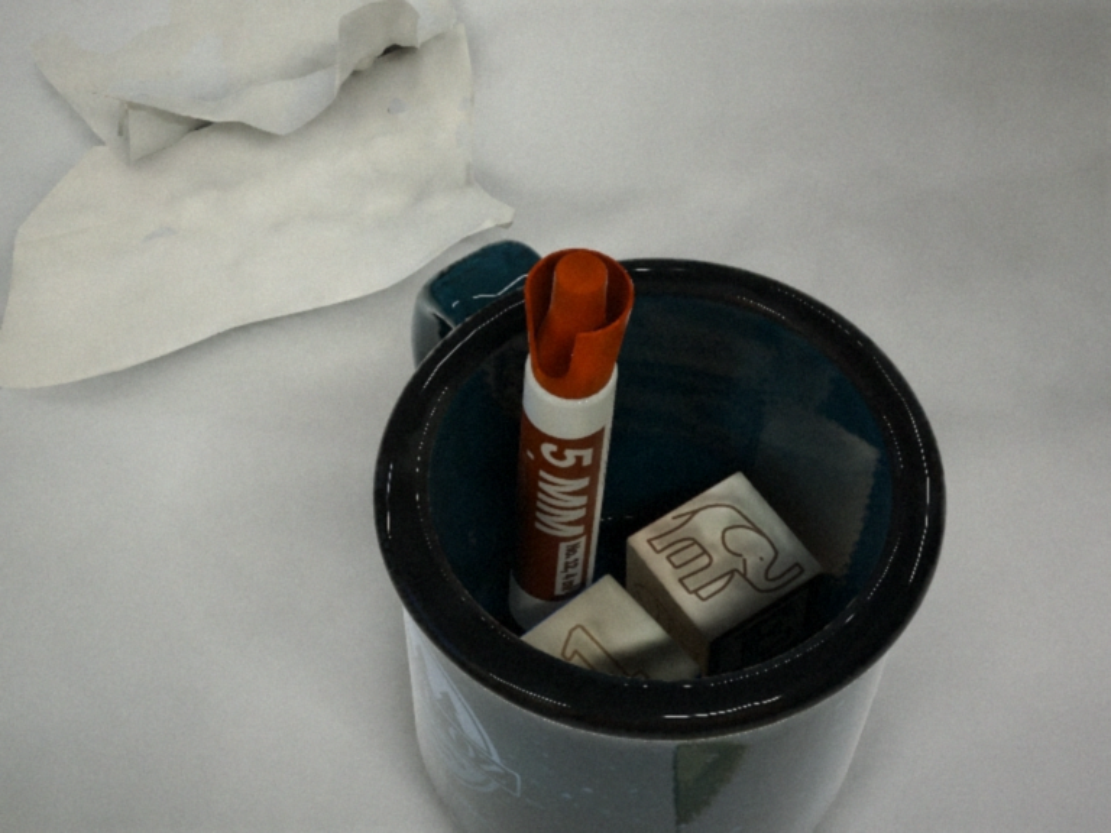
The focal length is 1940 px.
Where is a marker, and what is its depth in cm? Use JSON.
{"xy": [563, 551], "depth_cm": 38.9}
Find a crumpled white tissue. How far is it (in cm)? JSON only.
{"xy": [271, 44], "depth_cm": 54.1}
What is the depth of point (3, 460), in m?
0.467
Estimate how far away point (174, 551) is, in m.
0.452
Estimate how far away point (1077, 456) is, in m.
0.467
